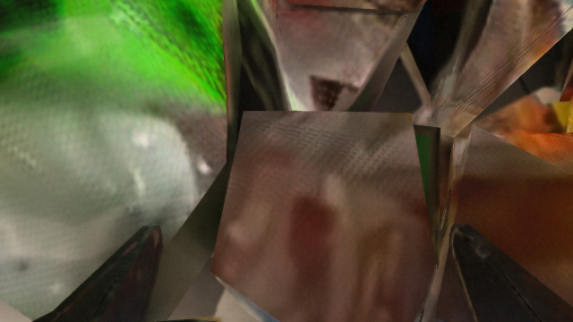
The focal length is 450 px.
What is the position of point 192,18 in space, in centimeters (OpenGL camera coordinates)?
(-2.1, 3.2, -10.2)

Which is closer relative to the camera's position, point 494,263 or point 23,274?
point 494,263

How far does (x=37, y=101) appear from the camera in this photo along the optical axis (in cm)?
9.3

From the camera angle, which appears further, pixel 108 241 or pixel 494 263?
pixel 108 241

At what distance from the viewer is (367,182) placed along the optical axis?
0.107 m

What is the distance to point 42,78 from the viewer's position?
0.091m

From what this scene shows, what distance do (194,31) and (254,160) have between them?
32mm

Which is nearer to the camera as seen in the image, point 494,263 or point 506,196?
point 494,263

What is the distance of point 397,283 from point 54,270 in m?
0.079

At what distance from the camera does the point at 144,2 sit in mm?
94

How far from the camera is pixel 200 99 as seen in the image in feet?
0.339

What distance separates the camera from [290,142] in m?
0.110

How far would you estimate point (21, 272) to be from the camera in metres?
0.104

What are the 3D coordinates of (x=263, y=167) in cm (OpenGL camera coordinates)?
(-0.5, -0.2, -10.6)

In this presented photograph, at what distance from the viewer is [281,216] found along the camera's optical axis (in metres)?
0.098

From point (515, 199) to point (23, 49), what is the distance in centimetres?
12.0

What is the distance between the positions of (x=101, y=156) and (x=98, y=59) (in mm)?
23
